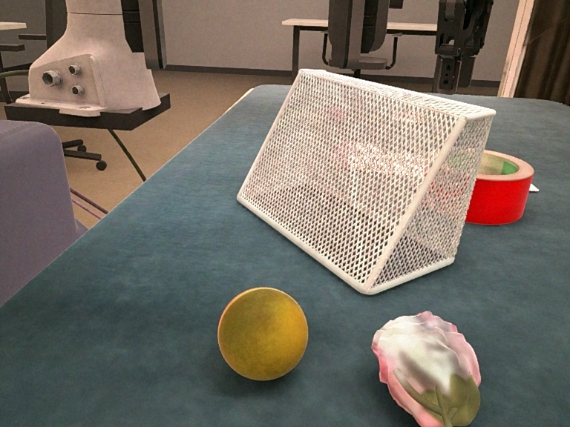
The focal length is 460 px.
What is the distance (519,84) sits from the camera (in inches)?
43.68

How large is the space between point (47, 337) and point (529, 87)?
1.16m

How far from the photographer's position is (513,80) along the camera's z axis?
1111 mm

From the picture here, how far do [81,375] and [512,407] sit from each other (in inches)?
8.93

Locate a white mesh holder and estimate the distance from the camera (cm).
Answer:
(421, 101), 33.7 cm

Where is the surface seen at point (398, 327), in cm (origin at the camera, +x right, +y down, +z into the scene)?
(5.6, 5.6, 22.6)

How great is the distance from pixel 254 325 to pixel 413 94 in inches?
9.19

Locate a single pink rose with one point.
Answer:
(449,382)

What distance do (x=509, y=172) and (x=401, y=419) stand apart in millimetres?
328

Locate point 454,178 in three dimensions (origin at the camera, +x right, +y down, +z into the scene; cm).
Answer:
(11.8, -2.5, 32.0)

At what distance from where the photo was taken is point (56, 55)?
0.70 meters

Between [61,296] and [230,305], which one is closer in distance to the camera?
[230,305]

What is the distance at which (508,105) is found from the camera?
0.96 m

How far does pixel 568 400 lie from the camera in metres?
0.24

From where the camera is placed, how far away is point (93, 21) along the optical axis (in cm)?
67.0

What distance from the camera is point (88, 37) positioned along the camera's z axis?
0.68m

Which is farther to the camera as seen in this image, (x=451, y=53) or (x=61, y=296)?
(x=451, y=53)

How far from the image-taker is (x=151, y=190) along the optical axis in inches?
19.10

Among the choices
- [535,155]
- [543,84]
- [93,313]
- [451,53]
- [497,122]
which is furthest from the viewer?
[543,84]
